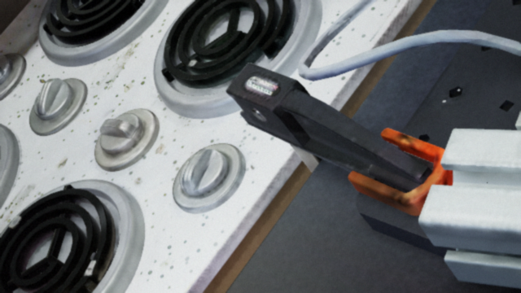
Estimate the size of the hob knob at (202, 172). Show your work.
True span ≈ 3.4 cm
Endpoints: (184, 191), (221, 153)
Span in the image = √((221 − 184)² + (191 − 153)²) = 53 px
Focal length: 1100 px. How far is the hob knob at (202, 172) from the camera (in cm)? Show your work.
Distance from the camera = focal length × true span / span in the image = 1100 × 3.4 / 53 = 70.6 cm
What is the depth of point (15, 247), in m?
0.757
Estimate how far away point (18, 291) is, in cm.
74.1
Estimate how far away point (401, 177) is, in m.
0.423
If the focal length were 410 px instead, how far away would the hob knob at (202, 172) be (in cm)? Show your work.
Distance from the camera = focal length × true span / span in the image = 410 × 3.4 / 53 = 26.3 cm
